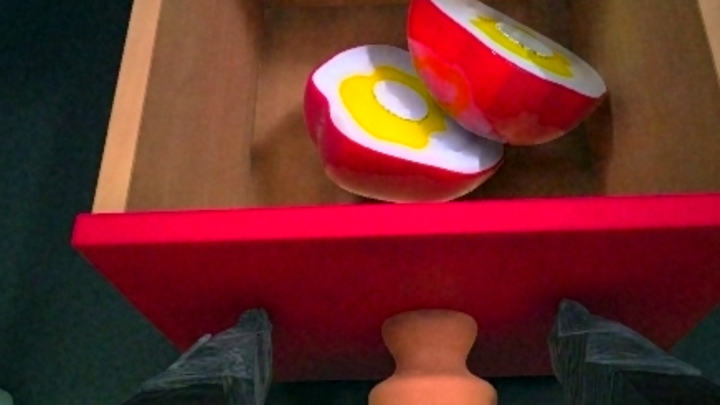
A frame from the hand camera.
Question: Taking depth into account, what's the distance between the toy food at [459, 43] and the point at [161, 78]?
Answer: ~2.8 inches.

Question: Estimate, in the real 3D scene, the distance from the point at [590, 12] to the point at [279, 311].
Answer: ~5.1 inches.

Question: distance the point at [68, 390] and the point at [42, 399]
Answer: ~0.3 inches.

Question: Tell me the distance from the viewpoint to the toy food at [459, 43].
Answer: ~6.8 inches.

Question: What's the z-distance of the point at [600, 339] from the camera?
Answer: ~4.7 inches.

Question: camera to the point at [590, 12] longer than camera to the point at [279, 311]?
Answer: Yep.

